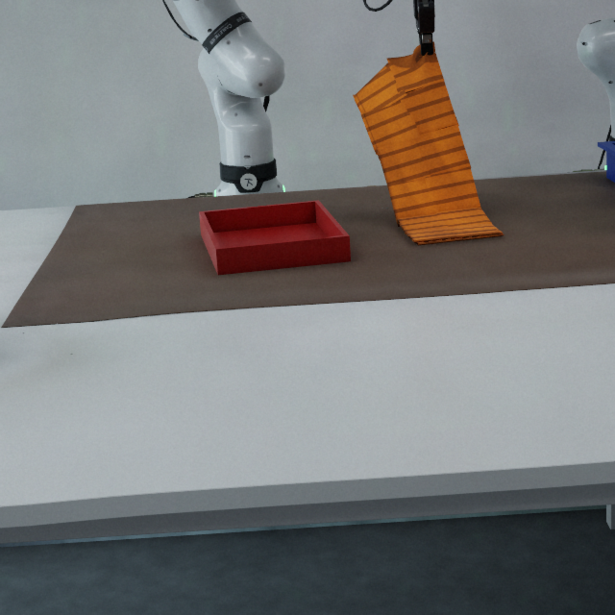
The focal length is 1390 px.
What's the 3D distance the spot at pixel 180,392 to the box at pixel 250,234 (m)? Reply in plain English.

The distance is about 0.78 m.

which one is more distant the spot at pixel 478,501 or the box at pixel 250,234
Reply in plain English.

I'd go with the box at pixel 250,234.

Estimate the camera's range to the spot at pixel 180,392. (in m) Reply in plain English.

It's 1.71 m away.

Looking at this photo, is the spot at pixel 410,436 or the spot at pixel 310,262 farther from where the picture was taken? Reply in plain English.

That would be the spot at pixel 310,262.

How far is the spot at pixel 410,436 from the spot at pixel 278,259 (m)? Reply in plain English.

roughly 0.75 m

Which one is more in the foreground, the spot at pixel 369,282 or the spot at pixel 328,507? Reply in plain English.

The spot at pixel 328,507 is closer to the camera.

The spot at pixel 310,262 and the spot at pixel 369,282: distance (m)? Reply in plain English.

Looks like 0.15 m.

